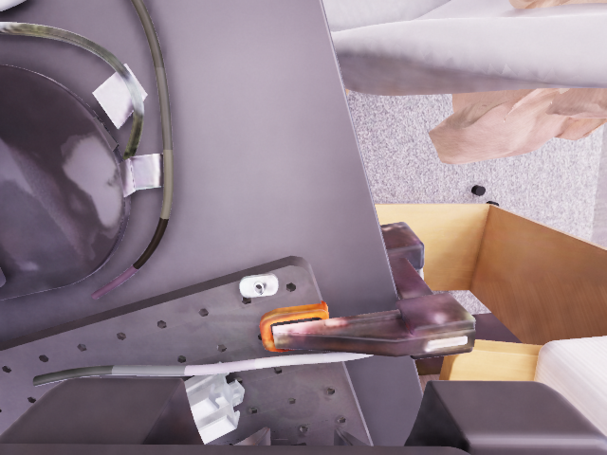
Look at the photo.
Of the clamp at pixel (x=410, y=329) and the spot at (x=90, y=353), the one with the larger depth is the spot at (x=90, y=353).
In camera coordinates, the spot at (x=170, y=435) has a depth of 0.042 m.
The camera depth at the spot at (x=329, y=347) is 0.147 m.
Relative to the camera, the spot at (x=339, y=186) sits at a depth of 0.151 m.
A string stretched from the spot at (x=339, y=186) to the clamp at pixel (x=410, y=329) would measure 0.076 m.
